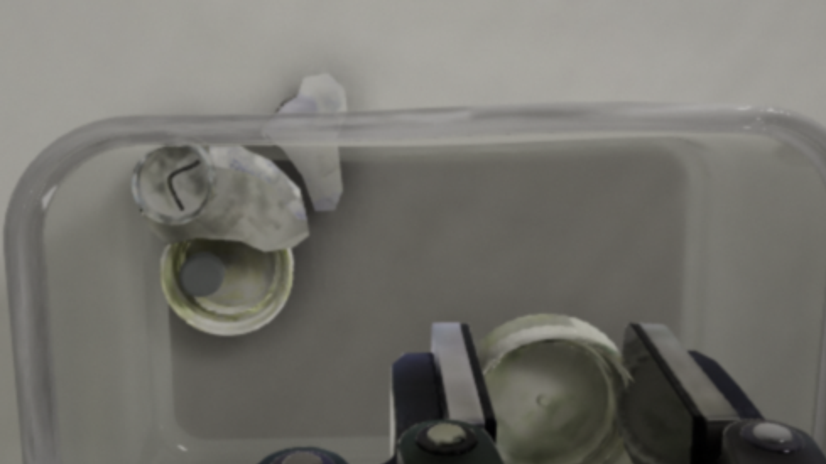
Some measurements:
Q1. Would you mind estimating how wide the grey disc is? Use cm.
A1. 1 centimetre

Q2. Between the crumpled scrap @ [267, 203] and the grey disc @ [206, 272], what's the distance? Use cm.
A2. 2 centimetres

